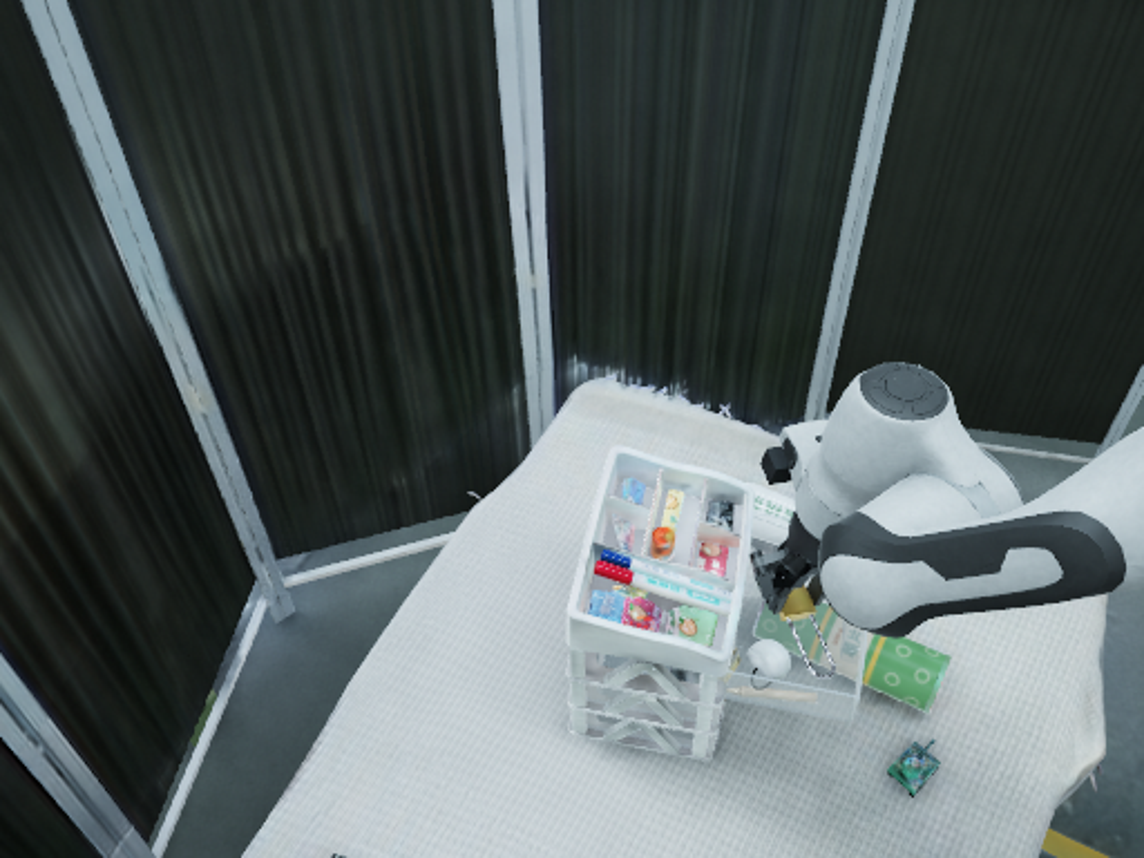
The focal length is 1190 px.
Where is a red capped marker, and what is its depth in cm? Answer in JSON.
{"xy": [682, 593], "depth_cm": 115.7}
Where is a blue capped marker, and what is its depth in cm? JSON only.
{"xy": [649, 570], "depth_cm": 116.4}
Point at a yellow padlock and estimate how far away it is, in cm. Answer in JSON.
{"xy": [794, 613], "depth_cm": 119.9}
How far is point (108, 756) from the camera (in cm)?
171.8
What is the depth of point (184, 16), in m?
1.36
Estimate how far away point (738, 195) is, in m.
1.87
